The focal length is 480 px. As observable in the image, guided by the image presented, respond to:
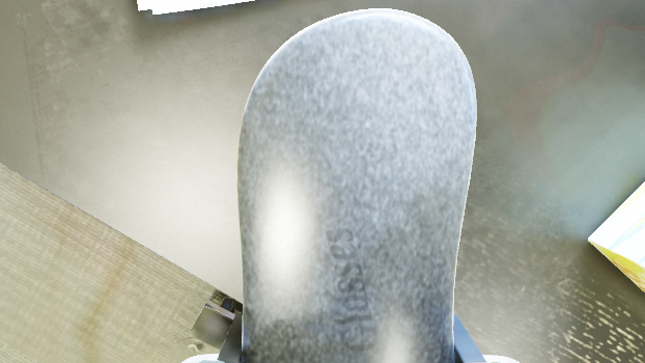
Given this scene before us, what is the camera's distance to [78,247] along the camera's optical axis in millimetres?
1039

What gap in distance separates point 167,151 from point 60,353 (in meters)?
1.021

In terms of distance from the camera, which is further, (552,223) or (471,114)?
(552,223)

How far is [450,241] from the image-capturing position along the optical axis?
5.52 inches

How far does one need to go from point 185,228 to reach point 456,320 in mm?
176

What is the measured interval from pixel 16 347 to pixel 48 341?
7.5cm

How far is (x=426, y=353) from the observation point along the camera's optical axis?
0.144 meters

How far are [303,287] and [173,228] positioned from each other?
0.559ft

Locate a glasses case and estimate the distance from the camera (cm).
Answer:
(363, 98), 13.2 cm

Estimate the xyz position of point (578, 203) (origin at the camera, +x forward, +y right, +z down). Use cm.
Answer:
(28.3, 15.2, 1.3)

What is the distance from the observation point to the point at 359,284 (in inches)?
5.41

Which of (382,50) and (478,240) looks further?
(478,240)

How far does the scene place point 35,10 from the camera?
0.881 ft

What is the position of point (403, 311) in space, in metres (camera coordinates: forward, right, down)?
(0.140, 0.024, 0.038)

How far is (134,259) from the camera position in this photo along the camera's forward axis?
104.3cm

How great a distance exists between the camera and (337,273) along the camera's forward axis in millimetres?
137

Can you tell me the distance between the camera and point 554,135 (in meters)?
0.277
